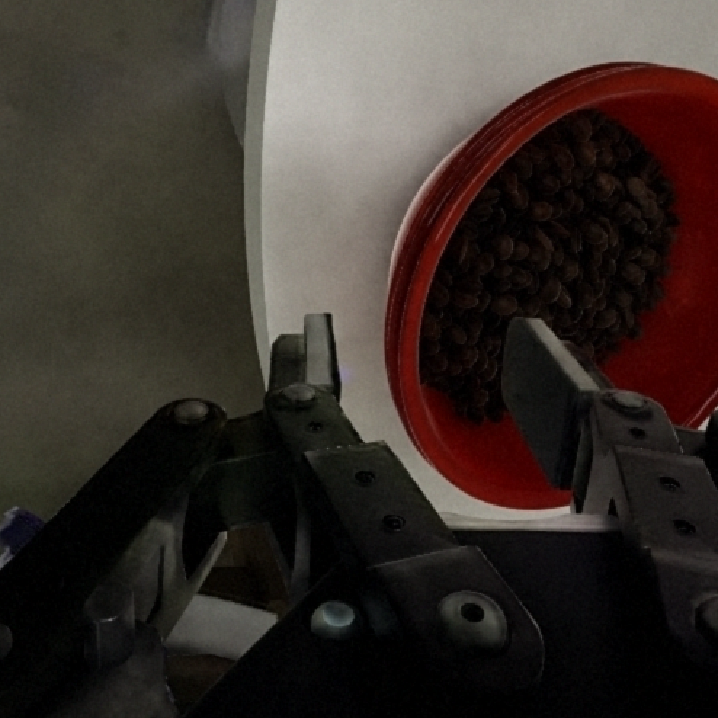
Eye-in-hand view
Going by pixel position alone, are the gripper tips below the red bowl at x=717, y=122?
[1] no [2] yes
[2] yes

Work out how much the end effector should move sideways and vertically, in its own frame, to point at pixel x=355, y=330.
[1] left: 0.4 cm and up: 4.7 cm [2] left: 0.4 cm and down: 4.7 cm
[2] left: 0.4 cm and down: 4.7 cm

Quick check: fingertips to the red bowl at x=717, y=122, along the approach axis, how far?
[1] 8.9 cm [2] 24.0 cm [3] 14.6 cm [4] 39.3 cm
[1] 8.9 cm

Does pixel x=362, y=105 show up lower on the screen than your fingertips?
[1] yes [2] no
[2] no

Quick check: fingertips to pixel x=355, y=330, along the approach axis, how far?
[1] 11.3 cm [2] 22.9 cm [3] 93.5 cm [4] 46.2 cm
[1] 11.3 cm

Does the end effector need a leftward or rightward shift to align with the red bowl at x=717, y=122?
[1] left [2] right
[2] right

